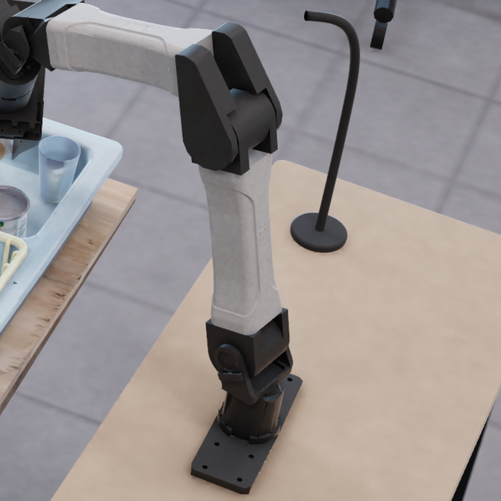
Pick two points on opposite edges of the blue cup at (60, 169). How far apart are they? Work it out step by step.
Actual size ~ 4.4 cm
Edges: (38, 169), (75, 169)
Apparent size = 75 - 38 = 37 px
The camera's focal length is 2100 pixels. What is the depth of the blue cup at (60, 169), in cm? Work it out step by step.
Depth = focal length * actual size / apparent size = 2100 * 4.4 / 37 = 249.7 cm
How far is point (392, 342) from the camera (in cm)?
248.2
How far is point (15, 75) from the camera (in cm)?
228.5
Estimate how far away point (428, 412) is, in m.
2.394
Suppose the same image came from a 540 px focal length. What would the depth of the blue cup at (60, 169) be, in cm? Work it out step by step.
Depth = focal length * actual size / apparent size = 540 * 4.4 / 37 = 64.2 cm
